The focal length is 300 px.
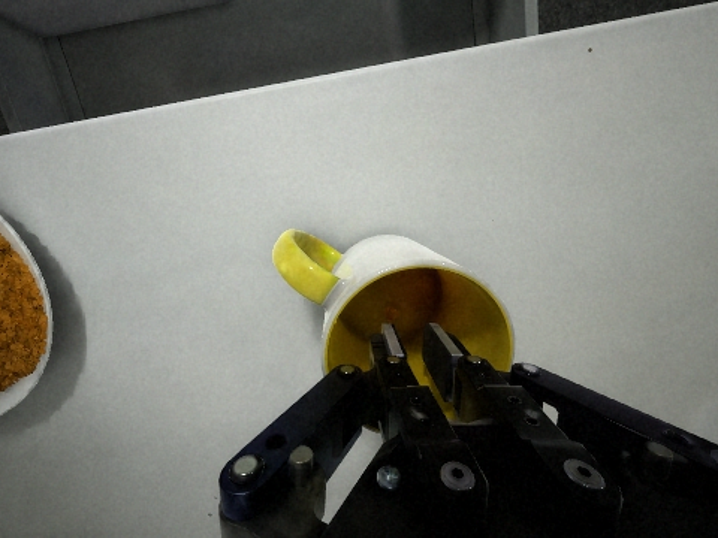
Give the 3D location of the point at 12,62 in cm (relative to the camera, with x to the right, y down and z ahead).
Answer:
(-35.8, -21.3, 29.8)

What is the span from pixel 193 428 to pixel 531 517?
9.89 inches

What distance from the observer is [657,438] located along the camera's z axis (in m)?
0.08

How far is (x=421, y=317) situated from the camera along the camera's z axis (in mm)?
220

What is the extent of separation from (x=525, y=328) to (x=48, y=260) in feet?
1.13

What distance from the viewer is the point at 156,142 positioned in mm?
189

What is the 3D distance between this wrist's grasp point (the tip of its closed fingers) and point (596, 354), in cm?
17.7

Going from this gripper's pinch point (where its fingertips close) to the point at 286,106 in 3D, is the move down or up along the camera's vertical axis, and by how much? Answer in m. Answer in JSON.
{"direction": "up", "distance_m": 0.141}

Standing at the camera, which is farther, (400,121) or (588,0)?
(588,0)

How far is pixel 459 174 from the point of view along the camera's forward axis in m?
0.21

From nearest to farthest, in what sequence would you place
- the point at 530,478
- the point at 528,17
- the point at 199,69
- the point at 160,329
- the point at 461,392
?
the point at 530,478 < the point at 461,392 < the point at 160,329 < the point at 528,17 < the point at 199,69

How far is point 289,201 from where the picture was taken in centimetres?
20.2

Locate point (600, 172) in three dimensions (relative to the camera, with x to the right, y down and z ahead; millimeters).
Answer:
(162, -65, 212)

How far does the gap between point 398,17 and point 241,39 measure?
18.5cm

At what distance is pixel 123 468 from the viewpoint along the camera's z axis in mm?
239

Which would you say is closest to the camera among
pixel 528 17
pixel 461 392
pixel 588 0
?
pixel 461 392

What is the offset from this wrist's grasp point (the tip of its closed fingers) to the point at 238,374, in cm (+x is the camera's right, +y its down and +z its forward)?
(-11.8, 4.2, 6.3)

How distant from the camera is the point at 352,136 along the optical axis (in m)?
0.20

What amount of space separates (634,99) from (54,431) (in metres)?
0.48

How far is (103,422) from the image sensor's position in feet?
0.75

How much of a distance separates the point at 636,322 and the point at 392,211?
205 mm

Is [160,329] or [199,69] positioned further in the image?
[199,69]

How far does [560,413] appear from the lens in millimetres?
102

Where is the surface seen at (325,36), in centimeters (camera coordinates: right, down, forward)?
(-4.1, -27.3, 35.5)

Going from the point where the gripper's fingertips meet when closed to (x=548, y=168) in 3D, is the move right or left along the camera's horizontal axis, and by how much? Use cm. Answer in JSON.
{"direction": "right", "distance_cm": 10.0}

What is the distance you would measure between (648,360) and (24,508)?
51.9 cm
